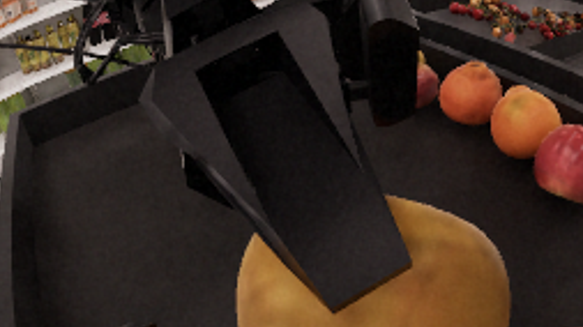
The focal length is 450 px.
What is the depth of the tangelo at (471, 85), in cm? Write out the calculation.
Physical size ≈ 8.9 cm
Endpoints: (471, 62), (471, 123)
Apparent size = 123 - 62 = 61 px
Depth = focal length · physical size / apparent size = 450 · 8.9 / 61 = 65.7 cm
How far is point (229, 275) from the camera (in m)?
0.454
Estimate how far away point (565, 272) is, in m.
0.432
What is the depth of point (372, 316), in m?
0.097
